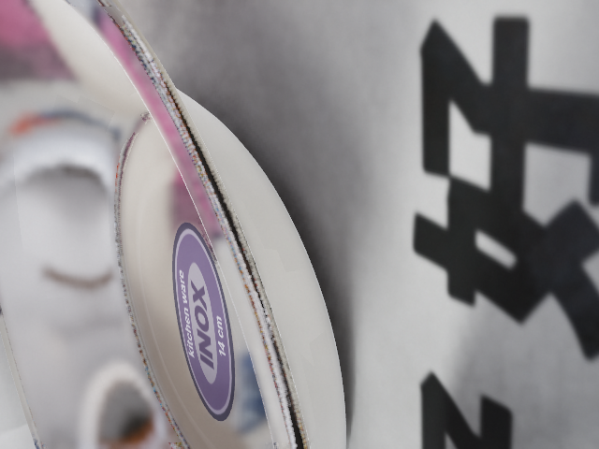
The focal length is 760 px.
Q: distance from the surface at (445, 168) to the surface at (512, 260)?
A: 0.5 inches
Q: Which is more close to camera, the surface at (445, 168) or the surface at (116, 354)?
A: The surface at (445, 168)
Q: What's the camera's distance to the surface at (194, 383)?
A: 6.6 inches
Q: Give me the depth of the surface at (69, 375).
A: 7.8 inches
